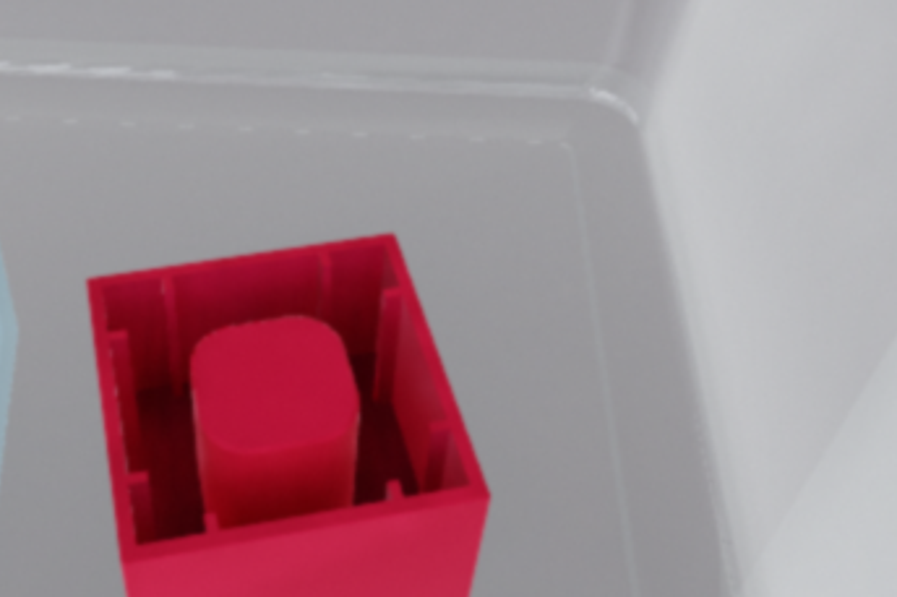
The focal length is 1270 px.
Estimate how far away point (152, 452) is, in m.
0.132
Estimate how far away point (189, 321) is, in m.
0.132
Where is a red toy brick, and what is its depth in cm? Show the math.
Position in the image: (262, 381)
Edge pixels: (109, 473), (463, 420)
Apparent span = √((463 − 109)² + (473 − 420)²) = 358 px
Actual span ≈ 3.2 cm
Distance = focal length × actual span ÷ apparent span = 1270 × 3.2 ÷ 358 = 11.4 cm
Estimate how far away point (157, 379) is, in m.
0.137
